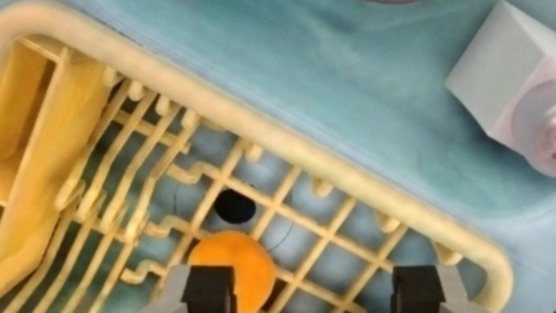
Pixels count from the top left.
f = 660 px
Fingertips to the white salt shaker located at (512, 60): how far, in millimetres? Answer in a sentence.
Distance from the claw tips to the white salt shaker located at (512, 60) is estimated at 104 mm.

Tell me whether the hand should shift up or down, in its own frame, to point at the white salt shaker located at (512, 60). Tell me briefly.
Move the gripper up.

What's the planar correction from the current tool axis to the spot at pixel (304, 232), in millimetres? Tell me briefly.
It's 5 mm to the left and 51 mm down.

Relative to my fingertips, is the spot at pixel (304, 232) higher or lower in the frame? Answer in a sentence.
In the frame, the spot at pixel (304, 232) appears higher than the fingertips.

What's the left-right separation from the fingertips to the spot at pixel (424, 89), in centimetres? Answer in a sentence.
In the left-right direction, the spot at pixel (424, 89) is displaced from the claw by 4 cm to the right.

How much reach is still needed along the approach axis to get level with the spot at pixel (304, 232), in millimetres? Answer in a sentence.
The fingertips would draw even with the spot at pixel (304, 232) after a forward move of 113 mm.

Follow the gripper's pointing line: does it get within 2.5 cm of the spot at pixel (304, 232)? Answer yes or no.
No.

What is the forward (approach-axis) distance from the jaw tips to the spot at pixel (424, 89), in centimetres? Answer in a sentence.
Depth-wise, along the approach, the spot at pixel (424, 89) lies in front of the fingers by 11 cm.

